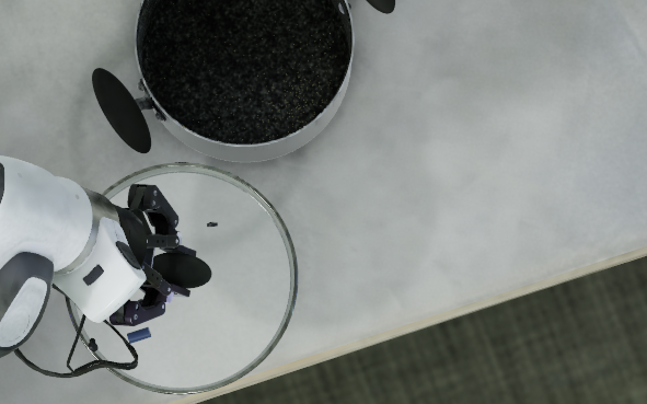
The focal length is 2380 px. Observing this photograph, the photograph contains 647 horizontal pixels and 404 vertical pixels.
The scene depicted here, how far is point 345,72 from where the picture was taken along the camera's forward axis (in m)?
2.437

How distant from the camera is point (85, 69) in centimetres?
254.0

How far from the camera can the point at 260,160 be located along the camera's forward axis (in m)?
2.498

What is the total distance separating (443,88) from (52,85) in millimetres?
418

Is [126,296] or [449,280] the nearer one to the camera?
[126,296]

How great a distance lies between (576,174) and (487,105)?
0.120 meters

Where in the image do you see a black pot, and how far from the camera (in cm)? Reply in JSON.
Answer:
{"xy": [267, 95], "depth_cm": 253.7}

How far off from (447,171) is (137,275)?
1.659 ft

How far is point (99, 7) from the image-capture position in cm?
255.2

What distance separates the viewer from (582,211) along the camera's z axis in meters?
2.525

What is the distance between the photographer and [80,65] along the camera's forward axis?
254.1 cm

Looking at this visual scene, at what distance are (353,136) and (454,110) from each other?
0.369ft

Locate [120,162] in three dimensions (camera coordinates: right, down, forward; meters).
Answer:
(-0.215, -0.042, 2.524)

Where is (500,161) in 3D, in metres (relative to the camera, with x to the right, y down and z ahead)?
(0.189, -0.043, 2.533)

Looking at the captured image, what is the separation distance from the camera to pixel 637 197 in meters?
2.529

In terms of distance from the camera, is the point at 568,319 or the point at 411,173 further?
the point at 568,319

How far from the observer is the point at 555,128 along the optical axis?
2540 millimetres

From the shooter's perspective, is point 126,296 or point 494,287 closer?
point 126,296
